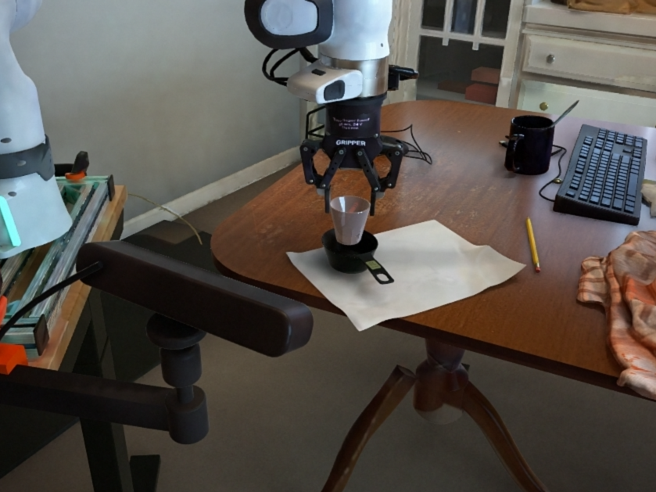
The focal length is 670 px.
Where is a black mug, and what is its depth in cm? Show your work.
Pixel: (532, 131)
Endpoints: (525, 175), (534, 115)
Span in the image = sqrt((534 - 525)^2 + (175 - 115)^2) = 61 px
True span: about 12.4 cm
Depth = focal length * true span / span in the image = 670 * 12.4 / 61 = 136.2 cm
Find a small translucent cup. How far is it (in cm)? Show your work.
Pixel: (353, 209)
Endpoints: (350, 195), (350, 244)
Span in the image = 244 - 195 = 49 px
True span: about 7.3 cm
Depth = focal length * true span / span in the image = 670 * 7.3 / 49 = 99.8 cm
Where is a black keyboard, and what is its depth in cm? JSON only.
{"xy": [595, 159], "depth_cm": 131.2}
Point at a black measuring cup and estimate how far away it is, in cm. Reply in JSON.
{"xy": [335, 257], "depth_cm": 96.3}
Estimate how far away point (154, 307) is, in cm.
43.3
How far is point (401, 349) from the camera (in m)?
2.14
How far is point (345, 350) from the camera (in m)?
2.14
